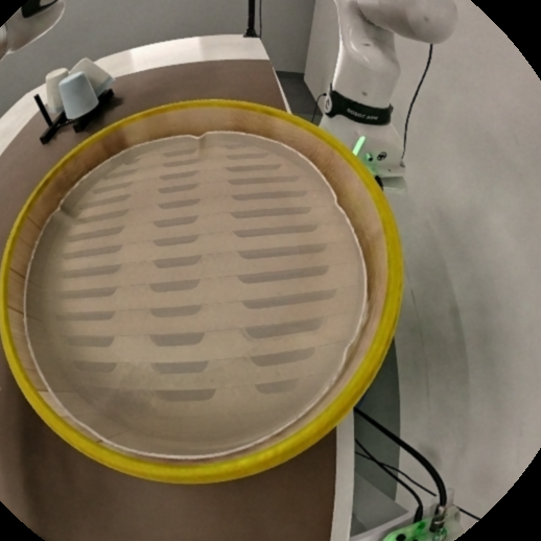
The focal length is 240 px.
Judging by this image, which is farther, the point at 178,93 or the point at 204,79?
the point at 204,79

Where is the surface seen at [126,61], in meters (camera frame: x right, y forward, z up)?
(-0.521, 0.522, 0.797)

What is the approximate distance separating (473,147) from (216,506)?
3.069 ft

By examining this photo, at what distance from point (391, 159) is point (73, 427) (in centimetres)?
57.1

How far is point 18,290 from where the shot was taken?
0.262 feet

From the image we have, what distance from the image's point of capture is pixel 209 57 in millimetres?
490

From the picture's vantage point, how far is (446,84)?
1.540 feet

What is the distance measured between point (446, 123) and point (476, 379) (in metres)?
0.820

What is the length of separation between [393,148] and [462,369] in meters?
0.692

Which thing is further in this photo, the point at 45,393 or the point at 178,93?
the point at 178,93

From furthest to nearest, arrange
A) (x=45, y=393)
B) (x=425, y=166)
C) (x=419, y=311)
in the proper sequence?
(x=419, y=311)
(x=425, y=166)
(x=45, y=393)

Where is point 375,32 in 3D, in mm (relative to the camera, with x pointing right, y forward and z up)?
(182, 216, 375)

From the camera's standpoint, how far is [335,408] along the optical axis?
69mm

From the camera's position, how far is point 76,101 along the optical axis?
0.833ft

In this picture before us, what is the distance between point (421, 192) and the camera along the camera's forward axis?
2.502ft

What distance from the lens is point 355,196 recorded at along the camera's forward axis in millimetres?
128

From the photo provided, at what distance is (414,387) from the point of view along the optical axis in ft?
2.558
